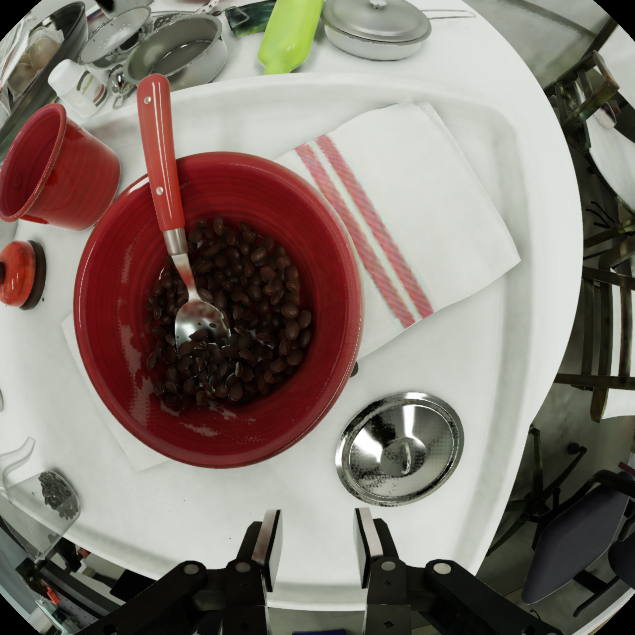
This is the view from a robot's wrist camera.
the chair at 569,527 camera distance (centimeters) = 45.8
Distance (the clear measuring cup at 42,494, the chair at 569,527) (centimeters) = 115.6
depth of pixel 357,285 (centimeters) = 12.4
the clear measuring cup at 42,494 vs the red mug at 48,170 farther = clear measuring cup
